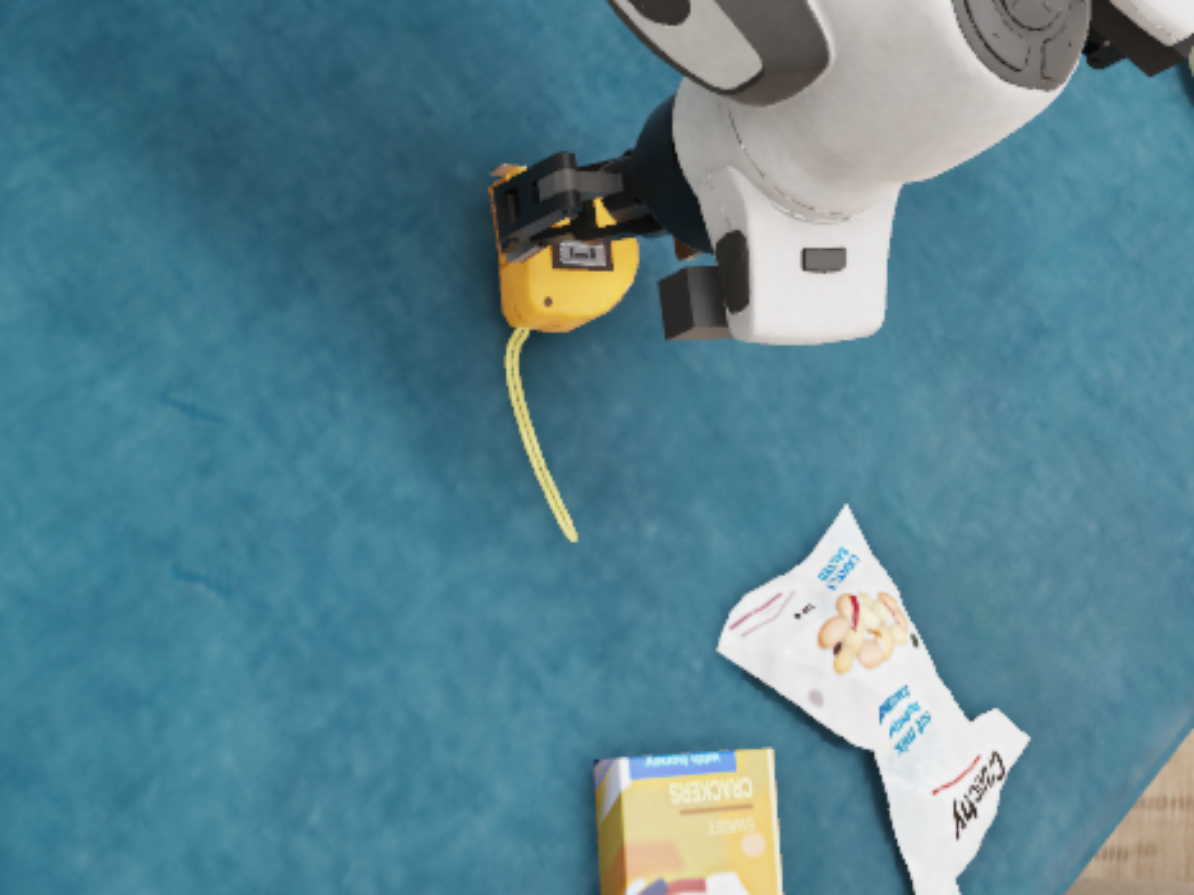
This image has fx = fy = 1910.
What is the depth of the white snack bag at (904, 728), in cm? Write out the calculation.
Actual size ≈ 17.7 cm
Opposite edges: (780, 575), (986, 829)
Apparent size = √((986 − 780)² + (829 − 575)²) = 327 px
Depth = focal length × actual size ÷ apparent size = 1910 × 17.7 ÷ 327 = 103.4 cm
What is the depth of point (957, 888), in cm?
101.1
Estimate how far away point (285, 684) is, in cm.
87.2
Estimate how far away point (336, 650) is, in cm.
88.6
